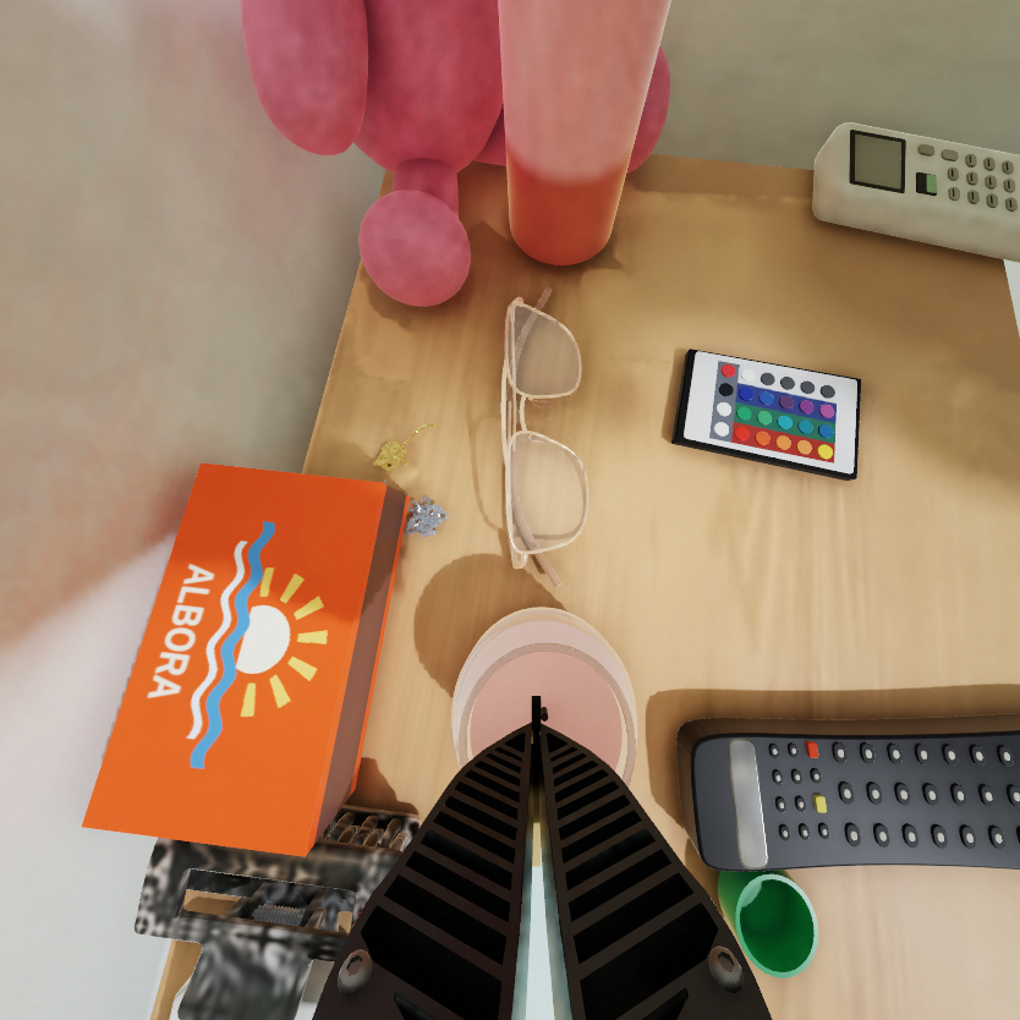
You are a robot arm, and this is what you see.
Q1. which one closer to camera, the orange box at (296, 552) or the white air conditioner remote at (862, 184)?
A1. The orange box is in front.

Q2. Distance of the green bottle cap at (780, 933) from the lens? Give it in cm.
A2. Close to 14.7cm.

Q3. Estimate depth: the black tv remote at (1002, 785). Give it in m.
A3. Estimated at 0.149m.

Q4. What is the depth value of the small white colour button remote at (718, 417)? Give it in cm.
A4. About 19.5cm from the camera.

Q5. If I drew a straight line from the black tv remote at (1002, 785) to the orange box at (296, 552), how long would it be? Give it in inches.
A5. It's about 11.5in.

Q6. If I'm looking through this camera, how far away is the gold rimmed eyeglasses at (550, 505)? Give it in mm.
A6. Around 180mm.

